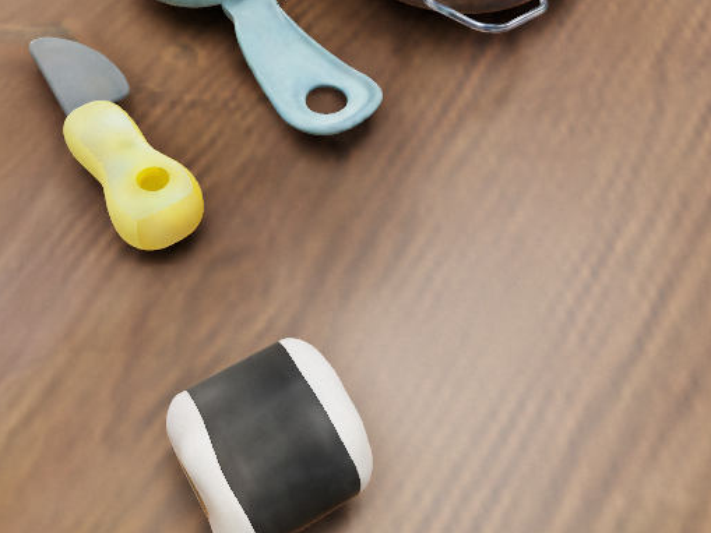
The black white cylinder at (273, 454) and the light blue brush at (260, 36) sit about 135 mm from each other.
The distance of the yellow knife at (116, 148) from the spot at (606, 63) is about 153 mm.
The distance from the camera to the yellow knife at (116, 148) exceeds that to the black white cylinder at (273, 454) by 49 mm.
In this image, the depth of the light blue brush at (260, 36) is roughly 236 mm.
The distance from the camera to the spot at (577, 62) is 249 mm.
